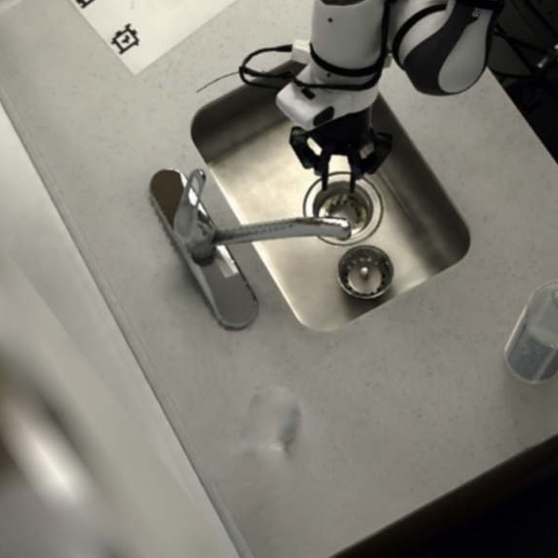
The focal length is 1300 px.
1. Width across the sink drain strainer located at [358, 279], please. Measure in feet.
0.3 feet.
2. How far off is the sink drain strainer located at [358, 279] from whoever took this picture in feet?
6.3 feet.
